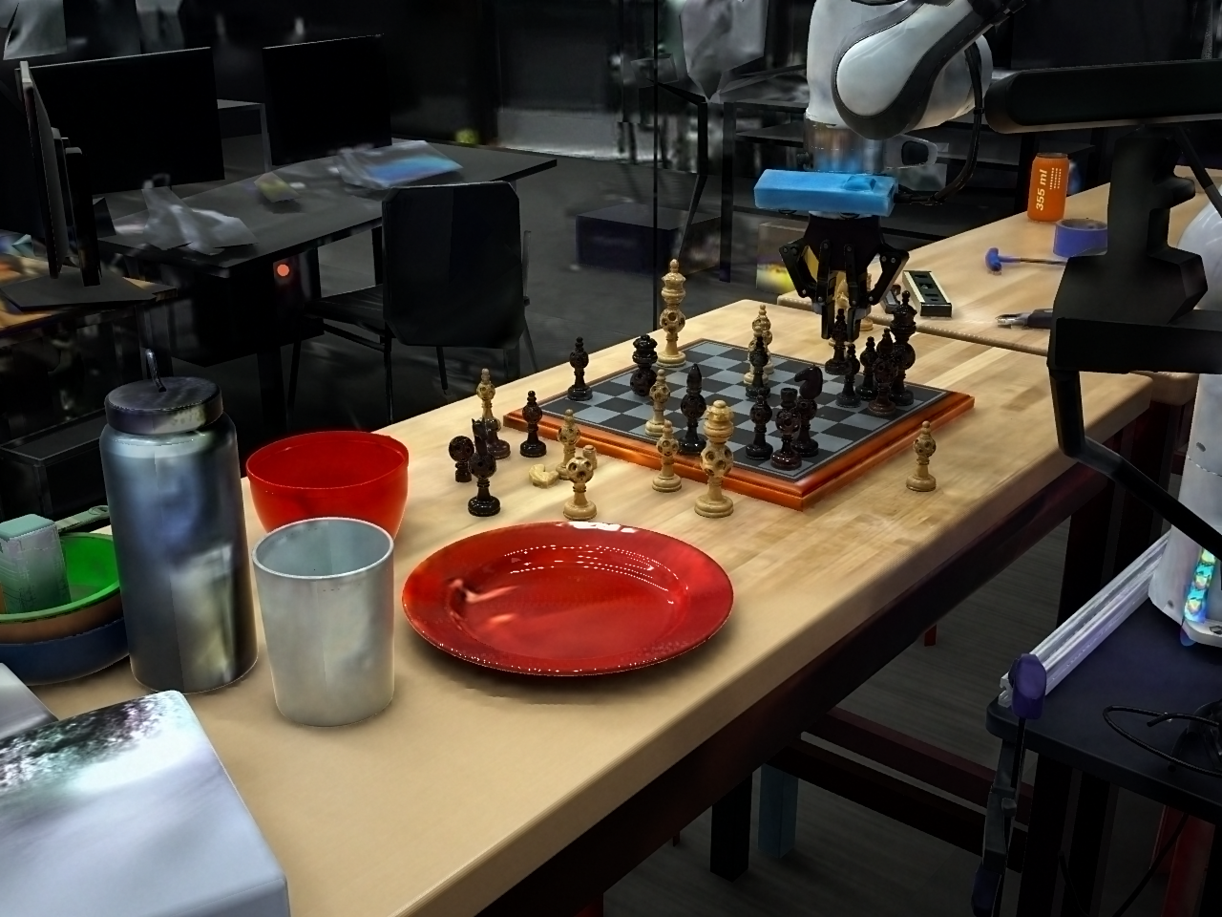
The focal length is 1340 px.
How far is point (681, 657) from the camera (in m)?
1.000
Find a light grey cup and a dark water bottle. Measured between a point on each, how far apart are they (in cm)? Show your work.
Light grey cup: pixel (319, 589), depth ≈ 86.6 cm
Dark water bottle: pixel (187, 490), depth ≈ 89.7 cm
Gap across the image ≈ 11.4 cm
Depth gap = 89.7 - 86.6 = 3.1 cm
Total distance = √(gap across the image² + depth gap²) = √(11.4² + 3.1²) = 11.8 cm
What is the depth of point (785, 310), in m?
1.914
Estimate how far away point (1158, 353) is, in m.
0.759
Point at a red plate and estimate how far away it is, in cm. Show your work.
Position in the image: (507, 619)
Edge pixels: (402, 598), (734, 598)
Size in the image = 734 - 402 = 332 px
True size ≈ 25.6 cm
Distance = focal length · true size / size in the image = 1340 · 25.6 / 332 = 103.3 cm
